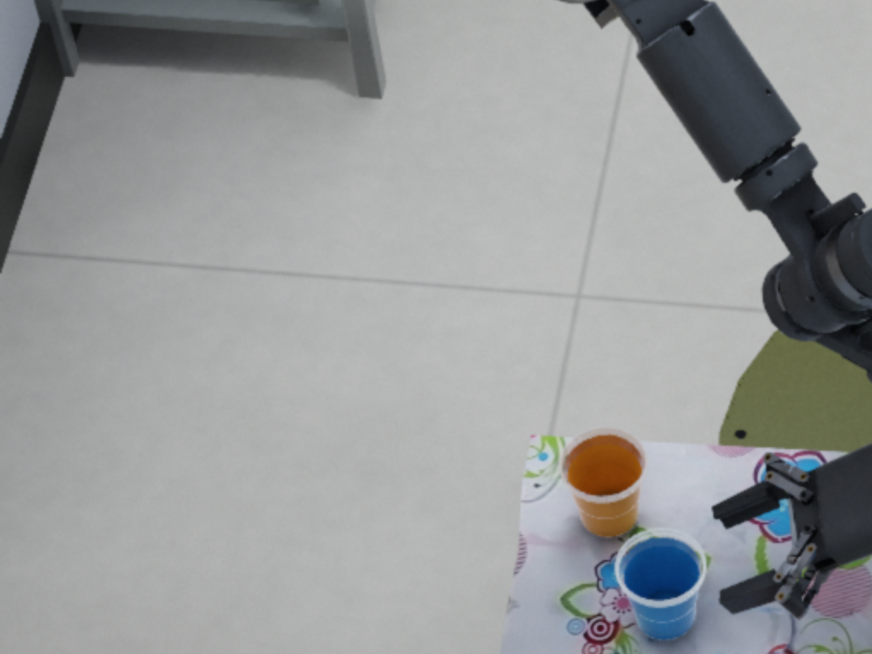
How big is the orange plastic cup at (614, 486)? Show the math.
True size ≈ 9.7 cm
Endpoints: (588, 430), (632, 526)
Size in pixels = √((632 − 588)² + (526 − 430)²) = 106 px
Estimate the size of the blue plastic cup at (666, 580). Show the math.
True size ≈ 9.6 cm
Endpoints: (643, 531), (690, 628)
Size in pixels = √((690 − 643)² + (628 − 531)²) = 108 px
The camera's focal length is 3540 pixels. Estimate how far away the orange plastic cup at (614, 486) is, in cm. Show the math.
Depth = focal length × true size ÷ size in pixels = 3540 × 9.7 ÷ 106 = 323.9 cm
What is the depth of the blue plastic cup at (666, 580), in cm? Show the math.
Depth = focal length × true size ÷ size in pixels = 3540 × 9.6 ÷ 108 = 314.7 cm
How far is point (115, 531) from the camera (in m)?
4.07
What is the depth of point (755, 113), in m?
2.66
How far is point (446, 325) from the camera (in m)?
4.22
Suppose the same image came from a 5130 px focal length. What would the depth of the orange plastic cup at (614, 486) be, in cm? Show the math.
Depth = focal length × true size ÷ size in pixels = 5130 × 9.7 ÷ 106 = 469.4 cm
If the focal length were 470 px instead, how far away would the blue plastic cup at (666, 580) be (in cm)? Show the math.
Depth = focal length × true size ÷ size in pixels = 470 × 9.6 ÷ 108 = 41.8 cm
